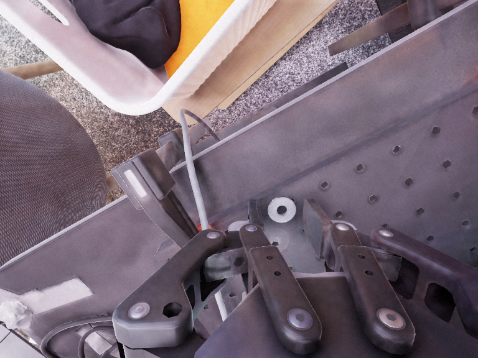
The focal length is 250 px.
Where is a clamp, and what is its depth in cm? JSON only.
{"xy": [142, 173], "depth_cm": 13.8}
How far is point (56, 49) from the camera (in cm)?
14.3
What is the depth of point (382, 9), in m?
0.824
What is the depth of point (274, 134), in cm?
17.5
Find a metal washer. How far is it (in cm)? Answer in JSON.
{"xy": [291, 206], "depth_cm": 17.6}
